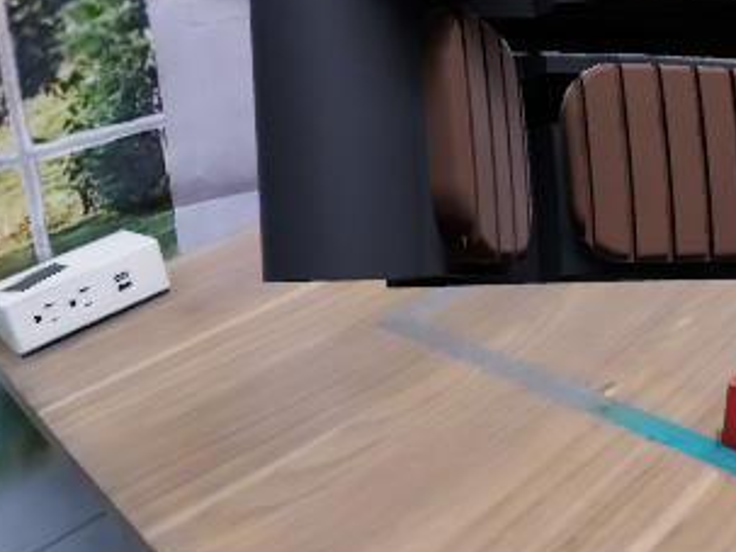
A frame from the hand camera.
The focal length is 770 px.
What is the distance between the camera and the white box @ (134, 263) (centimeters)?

59.7 cm or so.

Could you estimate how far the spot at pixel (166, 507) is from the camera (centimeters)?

Roughly 36.2 cm from the viewpoint.

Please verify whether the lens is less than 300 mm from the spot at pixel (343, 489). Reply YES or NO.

NO

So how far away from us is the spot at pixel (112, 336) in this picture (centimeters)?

56.0 cm, roughly.

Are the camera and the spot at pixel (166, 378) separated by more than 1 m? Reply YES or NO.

NO

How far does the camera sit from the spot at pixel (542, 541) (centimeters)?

30.7 cm or so.

